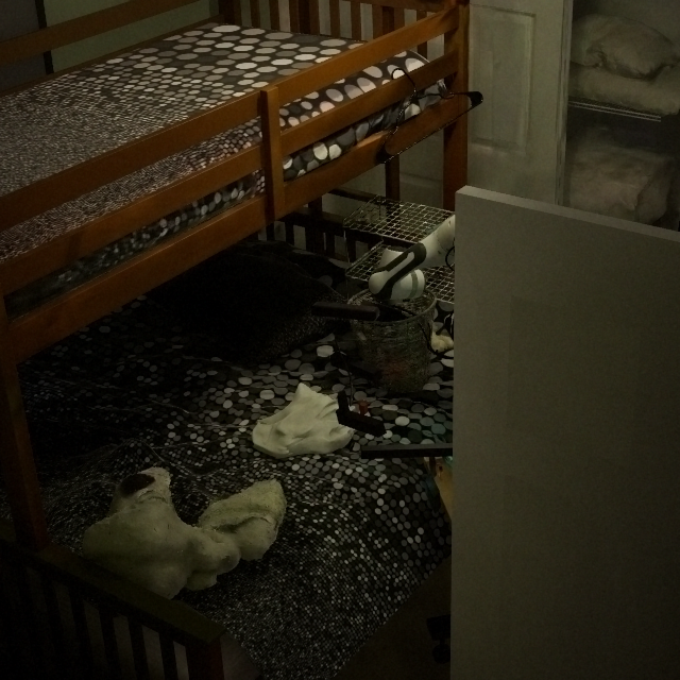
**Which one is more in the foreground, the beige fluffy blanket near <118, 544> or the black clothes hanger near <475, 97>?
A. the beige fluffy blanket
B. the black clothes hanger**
A

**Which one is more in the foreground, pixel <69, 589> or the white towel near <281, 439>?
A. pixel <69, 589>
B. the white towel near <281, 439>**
A

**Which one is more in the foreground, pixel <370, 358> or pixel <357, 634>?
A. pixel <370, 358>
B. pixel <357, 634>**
B

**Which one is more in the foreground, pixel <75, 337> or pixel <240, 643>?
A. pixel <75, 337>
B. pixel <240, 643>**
B

